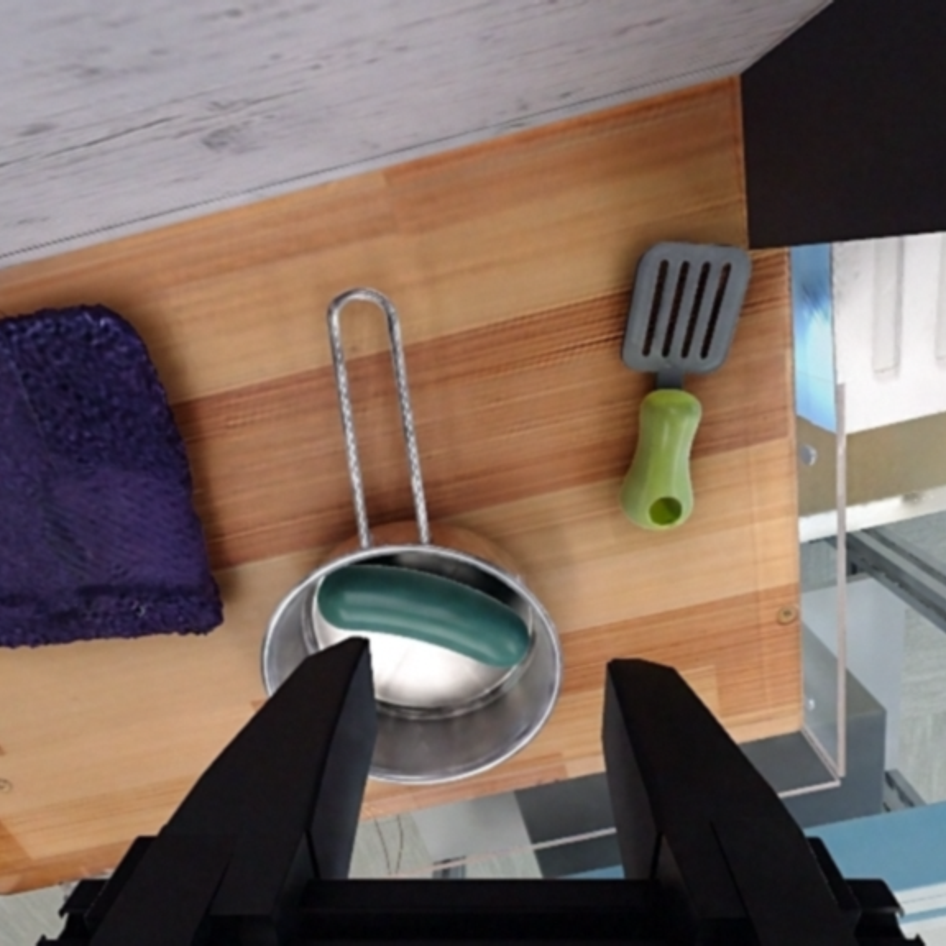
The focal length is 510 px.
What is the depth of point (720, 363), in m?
0.162
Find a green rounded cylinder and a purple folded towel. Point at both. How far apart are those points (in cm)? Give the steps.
Green rounded cylinder: at (419, 616), depth ≈ 16.7 cm
Purple folded towel: at (38, 459), depth ≈ 15.7 cm
Gap across the image ≈ 12.6 cm
Depth gap = 16.7 − 15.7 = 1.0 cm
Total distance = √(gap across the image² + depth gap²) = √(12.6² + 1.0²) = 12.6 cm
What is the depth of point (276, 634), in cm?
16.3
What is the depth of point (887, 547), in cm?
58.8
